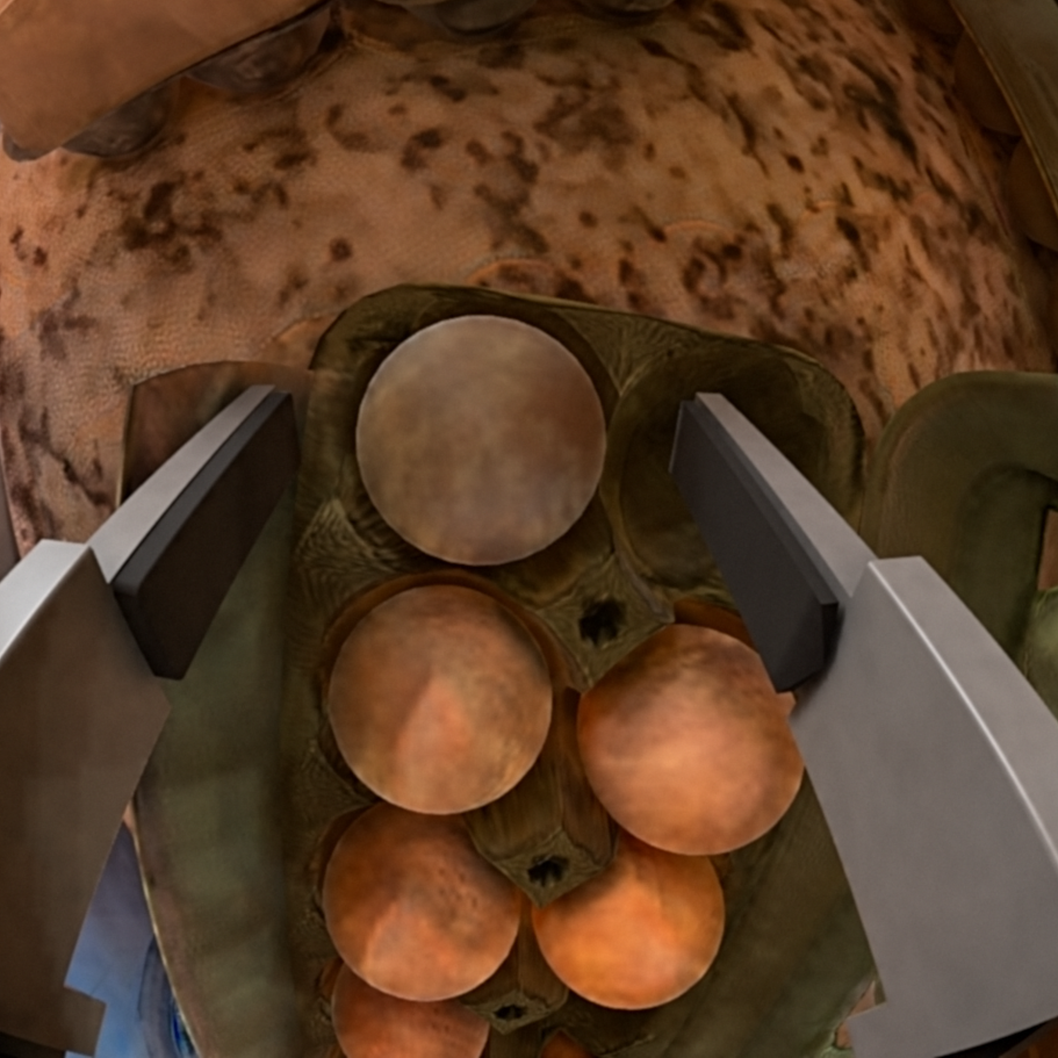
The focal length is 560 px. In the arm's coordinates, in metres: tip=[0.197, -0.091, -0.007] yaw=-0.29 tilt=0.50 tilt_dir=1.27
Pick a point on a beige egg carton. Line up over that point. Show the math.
Beige egg carton: at (129, 48)
Where the gripper would land: (485, 441)
Error right in the image ~ -0.085 m
Error up in the image ~ 0.089 m
Image right, in the arm's axes = (cos(yaw), sin(yaw)) = (cos(-0.29), sin(-0.29)) = (0.958, -0.286)
Image up, in the arm's axes = (-sin(yaw), cos(yaw)) = (0.286, 0.958)
Move = error right * image right + error up * image up = -0.085 * (0.958, -0.286) + 0.089 * (0.286, 0.958) = (-0.056, 0.110) m
New position = tip + move = (0.197, -0.091) + (-0.056, 0.110) = (0.141, 0.019) m
Length of the move = sqrt((-0.056)**2 + 0.110**2) = 0.123 m
Lined up already (within 0.02 m)? 0.123 >= 0.02, so no
